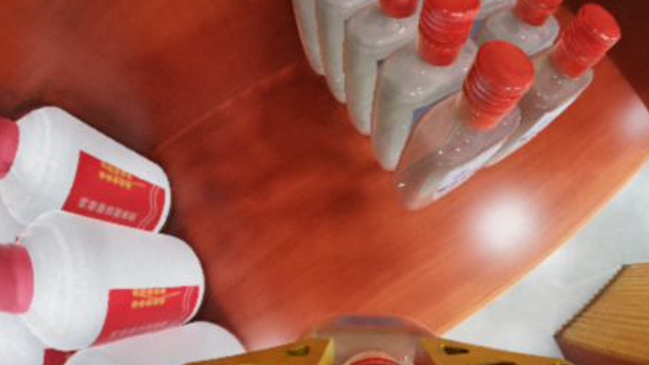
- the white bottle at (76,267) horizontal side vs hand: left
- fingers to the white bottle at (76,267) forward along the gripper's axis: 33 mm
